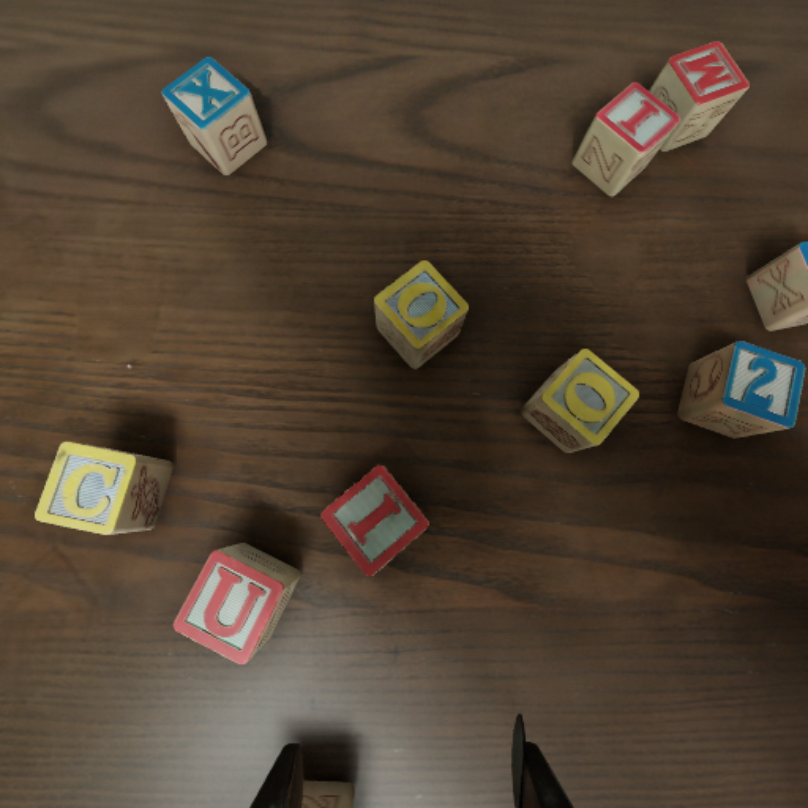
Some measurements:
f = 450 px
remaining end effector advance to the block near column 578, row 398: 99mm
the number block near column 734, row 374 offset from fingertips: 133mm to the right, 63mm up, 105mm forward
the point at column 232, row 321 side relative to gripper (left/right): left
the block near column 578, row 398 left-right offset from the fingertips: 68mm to the right
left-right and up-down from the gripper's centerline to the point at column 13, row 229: 196mm to the left, 122mm up
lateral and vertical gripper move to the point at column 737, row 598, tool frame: 142mm to the right, 31mm down
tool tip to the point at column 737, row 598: 168mm
